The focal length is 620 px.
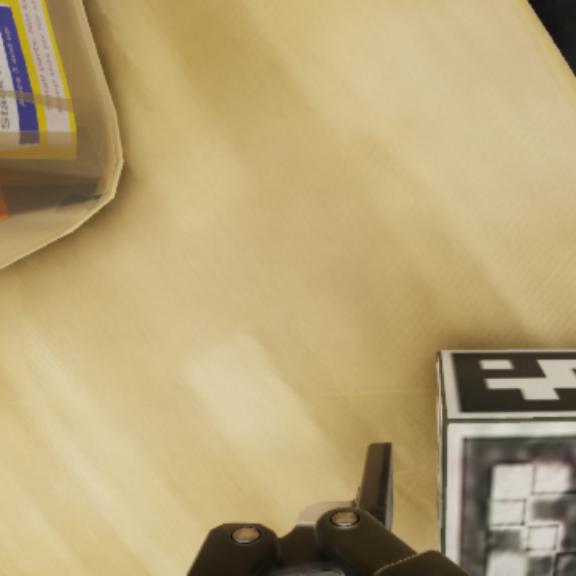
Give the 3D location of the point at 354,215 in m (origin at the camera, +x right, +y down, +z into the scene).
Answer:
(0.018, -0.021, 0.175)

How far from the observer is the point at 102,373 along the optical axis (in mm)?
202

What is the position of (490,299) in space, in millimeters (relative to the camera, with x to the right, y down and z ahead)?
(58, 3, 171)

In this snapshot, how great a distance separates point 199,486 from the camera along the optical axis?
202 mm

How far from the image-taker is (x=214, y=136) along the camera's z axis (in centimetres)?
17.9

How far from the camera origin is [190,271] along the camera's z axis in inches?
7.42

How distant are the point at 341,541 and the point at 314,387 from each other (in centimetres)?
8.5

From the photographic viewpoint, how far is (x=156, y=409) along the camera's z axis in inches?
7.87

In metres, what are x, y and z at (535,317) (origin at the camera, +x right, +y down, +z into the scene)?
(0.071, 0.008, 0.169)

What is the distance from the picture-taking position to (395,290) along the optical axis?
0.18 metres

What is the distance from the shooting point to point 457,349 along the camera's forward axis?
0.17m

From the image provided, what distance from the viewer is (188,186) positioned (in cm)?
18.4

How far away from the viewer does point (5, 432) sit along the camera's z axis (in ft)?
0.71

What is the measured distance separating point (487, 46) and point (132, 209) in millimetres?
114

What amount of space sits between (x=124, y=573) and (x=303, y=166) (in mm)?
164

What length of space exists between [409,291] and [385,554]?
9.2 centimetres
